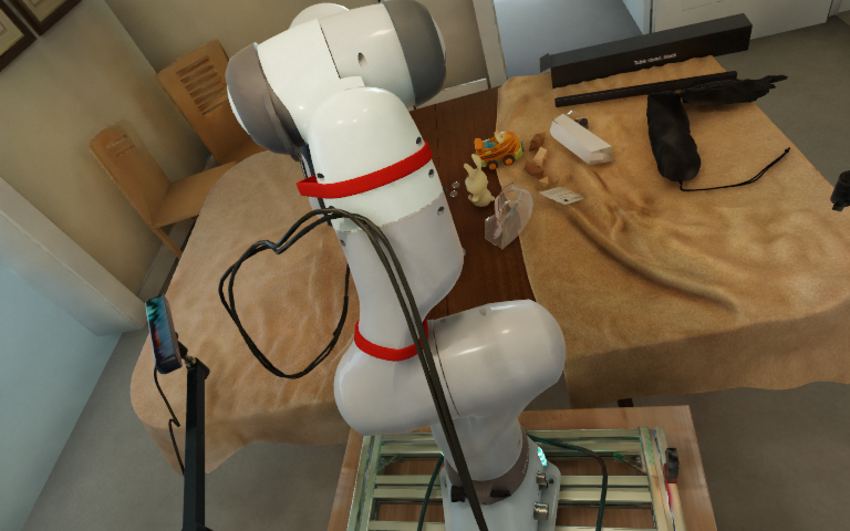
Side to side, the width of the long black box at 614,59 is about 0.3ft.
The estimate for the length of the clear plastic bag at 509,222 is 0.5ft.
